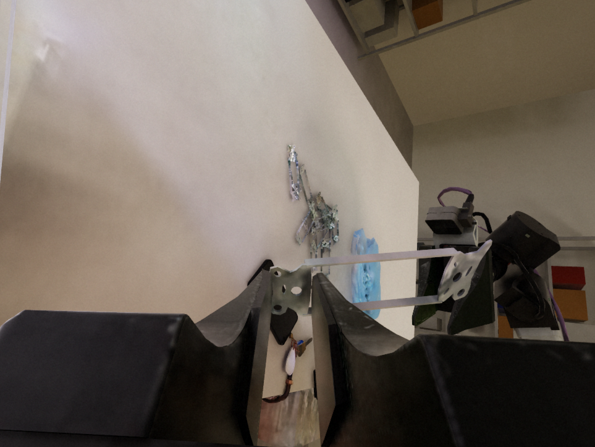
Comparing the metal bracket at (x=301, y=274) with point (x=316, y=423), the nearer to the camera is the metal bracket at (x=301, y=274).
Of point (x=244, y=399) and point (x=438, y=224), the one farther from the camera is point (x=438, y=224).
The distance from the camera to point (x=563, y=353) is 35 millimeters.
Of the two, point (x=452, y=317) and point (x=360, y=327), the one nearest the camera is point (x=360, y=327).
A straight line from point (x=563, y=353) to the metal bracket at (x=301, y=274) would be 111 millimeters long.
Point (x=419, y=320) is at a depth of 465 millimeters.
